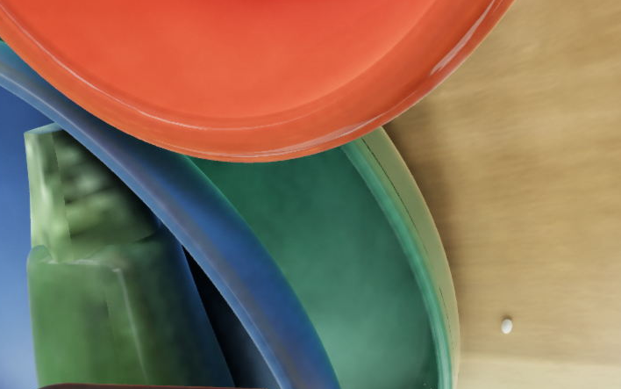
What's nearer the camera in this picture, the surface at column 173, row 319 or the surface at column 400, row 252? the surface at column 173, row 319
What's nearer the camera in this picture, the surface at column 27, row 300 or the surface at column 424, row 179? the surface at column 424, row 179
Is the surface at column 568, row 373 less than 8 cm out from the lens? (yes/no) no
